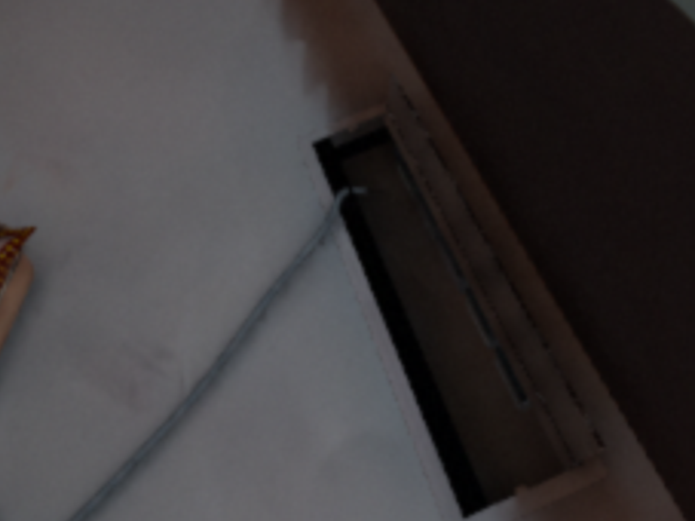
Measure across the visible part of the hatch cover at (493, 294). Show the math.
Real size ≈ 36.3 cm
Endpoints: (386, 103), (585, 459)
Apparent size = √((585 − 386)² + (459 − 103)²) = 408 px
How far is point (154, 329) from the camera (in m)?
0.531
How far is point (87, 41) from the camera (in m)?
0.763
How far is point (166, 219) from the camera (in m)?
0.593
